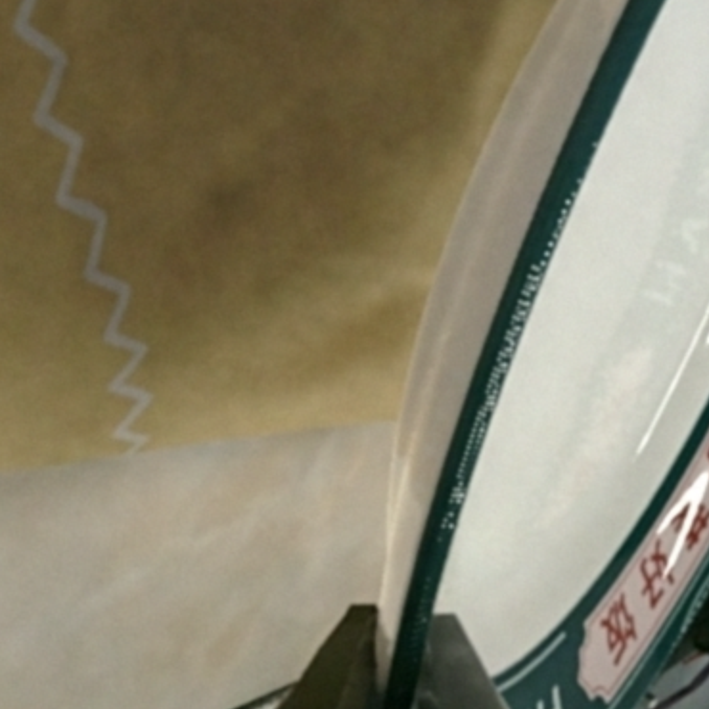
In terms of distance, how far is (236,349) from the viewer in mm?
265

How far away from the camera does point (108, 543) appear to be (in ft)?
0.930

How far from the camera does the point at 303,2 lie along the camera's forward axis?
9.14 inches

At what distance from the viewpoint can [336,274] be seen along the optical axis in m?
0.272

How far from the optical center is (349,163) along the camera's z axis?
26.6 centimetres

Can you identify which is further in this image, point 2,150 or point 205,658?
point 205,658

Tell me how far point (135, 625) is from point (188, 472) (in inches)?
1.77

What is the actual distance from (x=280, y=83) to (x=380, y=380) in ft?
0.304

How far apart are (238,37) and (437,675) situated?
141 millimetres

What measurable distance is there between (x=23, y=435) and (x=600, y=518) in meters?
0.113

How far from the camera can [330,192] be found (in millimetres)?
263

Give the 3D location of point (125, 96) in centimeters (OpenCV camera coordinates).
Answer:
(-3.9, -4.4, 21.5)

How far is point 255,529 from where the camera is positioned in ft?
1.067

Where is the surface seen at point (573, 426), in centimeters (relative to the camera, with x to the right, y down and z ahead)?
(3.8, 1.2, 20.5)

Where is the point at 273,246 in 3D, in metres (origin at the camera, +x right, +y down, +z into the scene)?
(-0.017, -0.022, 0.256)

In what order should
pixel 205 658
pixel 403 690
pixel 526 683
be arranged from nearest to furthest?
pixel 403 690, pixel 526 683, pixel 205 658

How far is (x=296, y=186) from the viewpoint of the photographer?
0.840ft

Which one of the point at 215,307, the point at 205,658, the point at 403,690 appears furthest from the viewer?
the point at 205,658

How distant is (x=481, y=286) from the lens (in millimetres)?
100

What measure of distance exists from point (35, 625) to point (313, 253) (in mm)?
107

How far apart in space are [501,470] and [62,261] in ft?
0.305

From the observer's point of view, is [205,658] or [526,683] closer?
[526,683]
